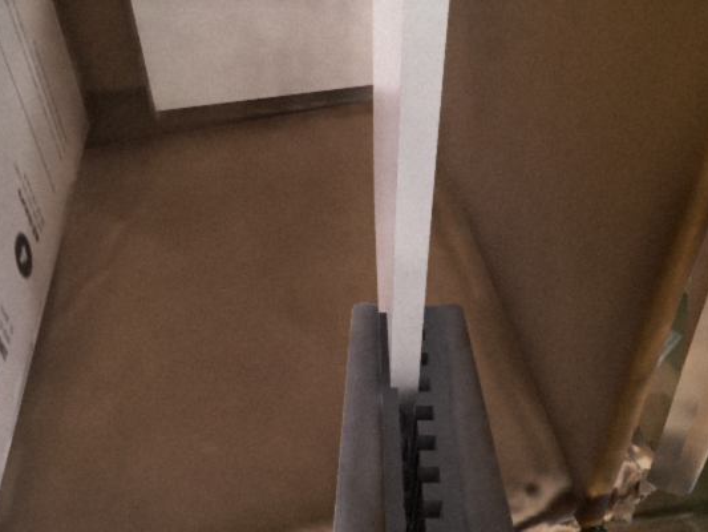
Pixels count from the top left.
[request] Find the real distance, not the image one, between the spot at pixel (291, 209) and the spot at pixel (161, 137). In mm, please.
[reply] 66
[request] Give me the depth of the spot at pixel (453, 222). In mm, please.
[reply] 216
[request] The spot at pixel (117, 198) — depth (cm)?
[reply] 23.5
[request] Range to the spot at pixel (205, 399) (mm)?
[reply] 175
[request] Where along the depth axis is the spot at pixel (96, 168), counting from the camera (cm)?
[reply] 24.7
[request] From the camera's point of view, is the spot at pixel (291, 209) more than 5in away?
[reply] yes
